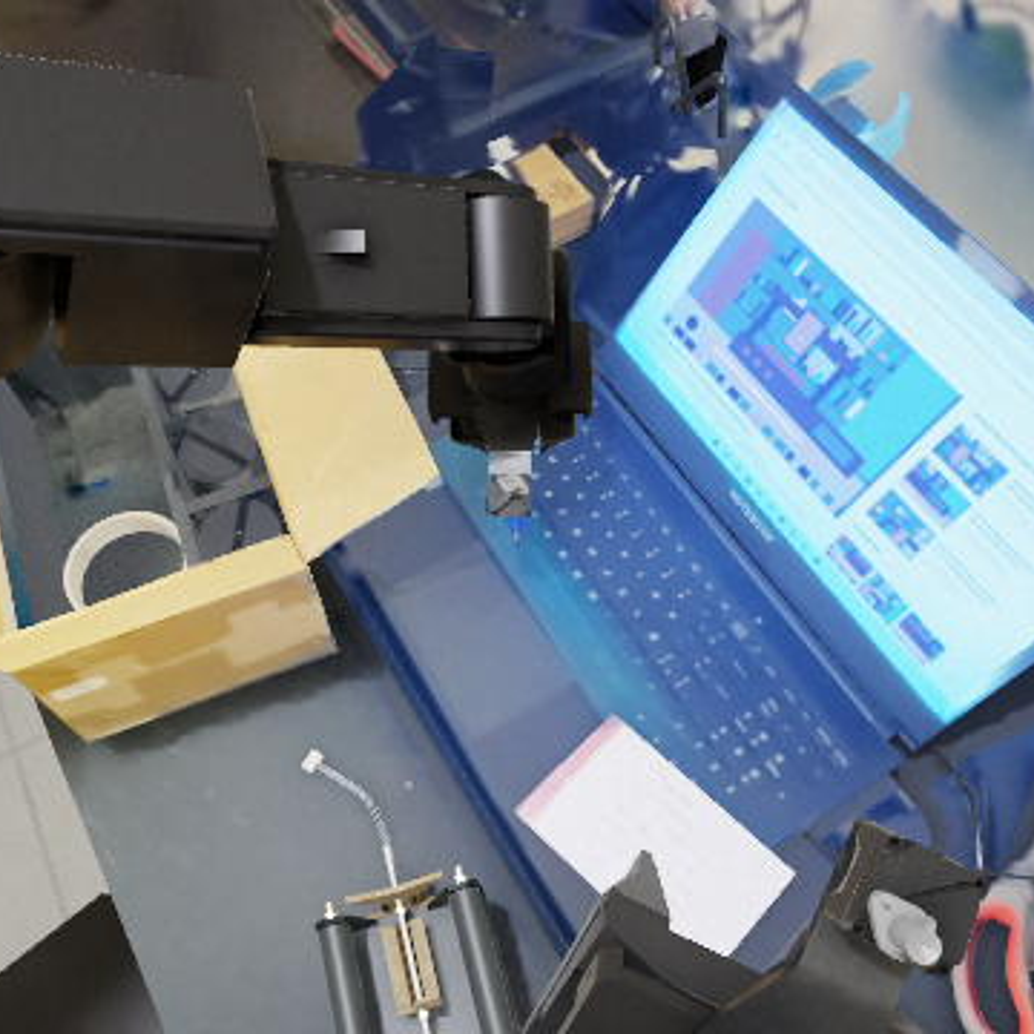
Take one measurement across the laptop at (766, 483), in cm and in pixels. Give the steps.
Real size ≈ 42.8 cm
Opposite edges: (437, 727), (1030, 289)
Size in the image = √((1030 - 437)² + (727 - 289)²) = 737 px
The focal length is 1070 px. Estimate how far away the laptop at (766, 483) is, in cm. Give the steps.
Depth = focal length · real size / size in the image = 1070 · 42.8 / 737 = 62.1 cm
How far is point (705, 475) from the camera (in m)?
0.749
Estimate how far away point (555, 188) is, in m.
0.901
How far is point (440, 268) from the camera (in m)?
0.498
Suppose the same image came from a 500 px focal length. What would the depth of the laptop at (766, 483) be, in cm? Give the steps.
Depth = focal length · real size / size in the image = 500 · 42.8 / 737 = 29.0 cm
